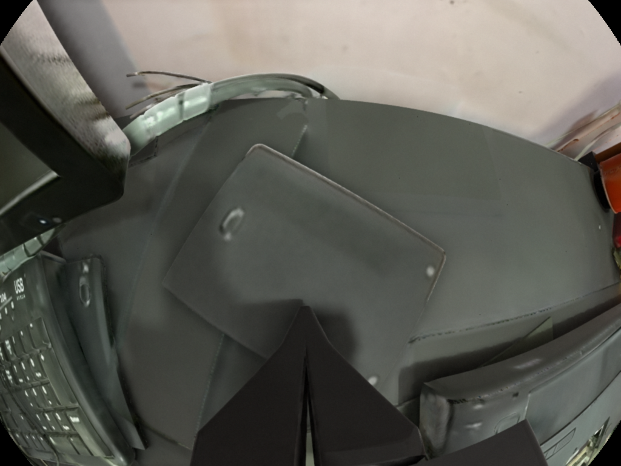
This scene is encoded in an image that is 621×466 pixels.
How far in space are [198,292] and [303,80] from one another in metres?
0.136

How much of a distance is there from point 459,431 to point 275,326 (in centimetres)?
9.9

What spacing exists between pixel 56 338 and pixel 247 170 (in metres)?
0.154

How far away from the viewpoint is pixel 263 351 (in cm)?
10.7

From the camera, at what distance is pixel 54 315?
84mm

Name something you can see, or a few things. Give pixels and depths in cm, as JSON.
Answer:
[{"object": "dark grey cover plate", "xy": [280, 219], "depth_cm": 12.2}]

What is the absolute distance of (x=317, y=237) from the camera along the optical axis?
120 millimetres

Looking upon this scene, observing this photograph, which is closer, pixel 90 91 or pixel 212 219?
pixel 90 91

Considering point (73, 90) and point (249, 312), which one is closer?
point (73, 90)

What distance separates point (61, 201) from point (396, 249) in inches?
5.73

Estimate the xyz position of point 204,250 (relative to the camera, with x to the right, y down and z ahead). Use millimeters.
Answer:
(-53, 9, 116)

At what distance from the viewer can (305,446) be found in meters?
0.067

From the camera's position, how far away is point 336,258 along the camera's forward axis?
0.389 feet

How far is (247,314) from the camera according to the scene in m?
0.111

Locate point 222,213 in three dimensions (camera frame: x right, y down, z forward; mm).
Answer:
(-44, -10, 121)

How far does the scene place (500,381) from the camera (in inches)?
3.01

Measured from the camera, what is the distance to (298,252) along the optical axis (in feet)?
0.388

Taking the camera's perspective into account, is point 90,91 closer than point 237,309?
Yes
